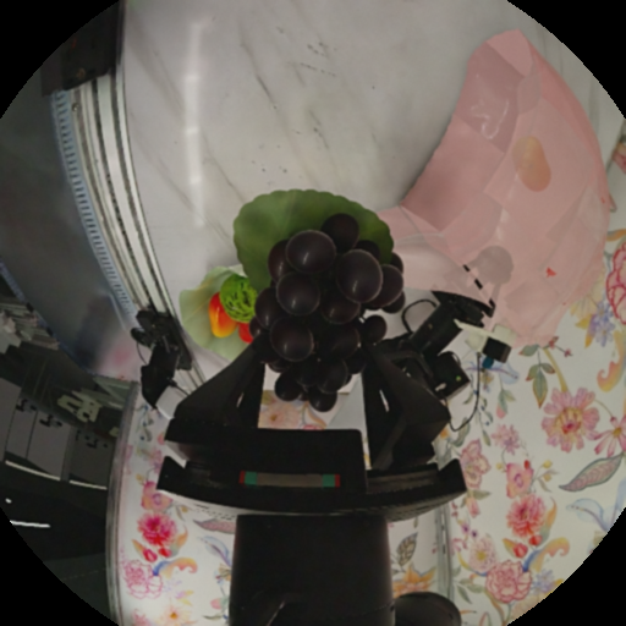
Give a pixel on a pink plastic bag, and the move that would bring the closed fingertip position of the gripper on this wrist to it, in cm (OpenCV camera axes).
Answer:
(552,208), offset (19.7, -10.6, -2.5)

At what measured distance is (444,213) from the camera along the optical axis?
0.237 meters

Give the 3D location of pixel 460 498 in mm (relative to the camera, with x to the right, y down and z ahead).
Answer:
(445, 559, 529)

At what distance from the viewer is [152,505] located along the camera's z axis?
0.481m

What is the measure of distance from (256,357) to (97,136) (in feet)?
1.102

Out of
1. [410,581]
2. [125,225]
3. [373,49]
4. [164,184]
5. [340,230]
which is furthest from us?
[410,581]

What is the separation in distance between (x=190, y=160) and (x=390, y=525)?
94.6 centimetres

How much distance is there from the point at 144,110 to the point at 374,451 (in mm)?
363

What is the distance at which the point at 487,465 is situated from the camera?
48.5cm

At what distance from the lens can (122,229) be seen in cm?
29.0

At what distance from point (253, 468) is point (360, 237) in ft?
0.366

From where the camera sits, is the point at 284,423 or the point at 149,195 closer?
the point at 149,195

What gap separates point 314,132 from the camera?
21.6 centimetres

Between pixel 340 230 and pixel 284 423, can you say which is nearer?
pixel 340 230

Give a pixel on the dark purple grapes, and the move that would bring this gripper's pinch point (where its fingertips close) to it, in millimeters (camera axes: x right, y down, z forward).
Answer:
[300, 308], offset (-5, -22, -54)

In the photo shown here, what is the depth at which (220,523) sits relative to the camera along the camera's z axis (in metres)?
0.499

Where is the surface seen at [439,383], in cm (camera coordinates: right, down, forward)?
(18.8, 10.4, 33.4)

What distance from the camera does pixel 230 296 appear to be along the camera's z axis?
30.6 cm

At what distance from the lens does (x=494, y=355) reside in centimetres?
26.5
